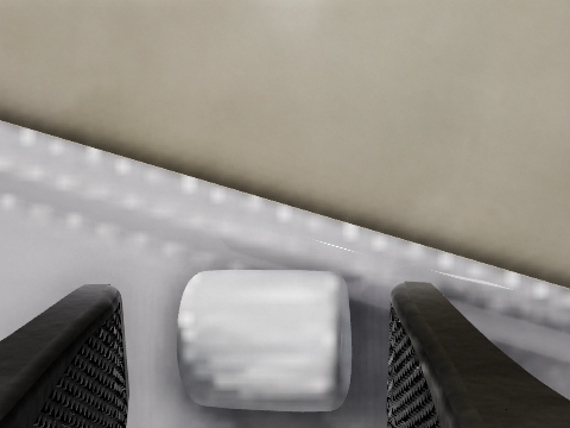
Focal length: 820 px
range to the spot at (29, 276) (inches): 5.4
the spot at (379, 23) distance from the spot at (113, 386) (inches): 2.8
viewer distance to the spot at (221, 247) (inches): 5.2
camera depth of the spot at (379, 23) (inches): 5.3
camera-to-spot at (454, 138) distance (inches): 5.4
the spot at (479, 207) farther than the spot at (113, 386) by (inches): 1.0
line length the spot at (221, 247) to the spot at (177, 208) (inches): 0.4
